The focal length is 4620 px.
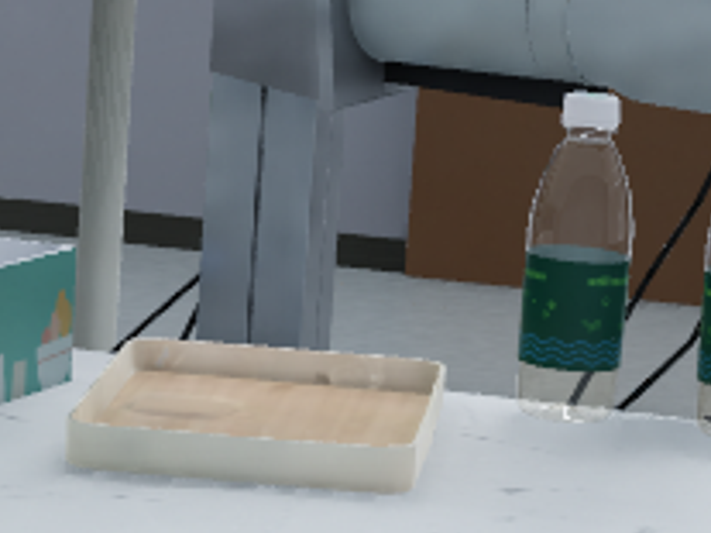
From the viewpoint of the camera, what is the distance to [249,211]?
3.22 m

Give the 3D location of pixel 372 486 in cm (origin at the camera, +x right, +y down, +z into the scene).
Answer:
(0.9, 11.5, 241.7)

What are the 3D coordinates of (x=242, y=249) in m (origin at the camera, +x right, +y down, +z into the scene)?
(-0.079, -0.012, 3.223)

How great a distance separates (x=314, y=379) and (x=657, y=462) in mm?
243

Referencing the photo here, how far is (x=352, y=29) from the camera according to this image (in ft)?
9.80

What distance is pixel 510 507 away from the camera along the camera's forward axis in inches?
94.91

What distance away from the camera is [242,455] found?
95.25 inches

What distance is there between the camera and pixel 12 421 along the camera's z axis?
255.8 centimetres

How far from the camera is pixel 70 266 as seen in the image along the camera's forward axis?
2679 mm

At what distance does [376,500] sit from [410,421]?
0.21 metres

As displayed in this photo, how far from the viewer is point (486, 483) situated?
8.111 ft

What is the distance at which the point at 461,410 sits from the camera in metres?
2.69
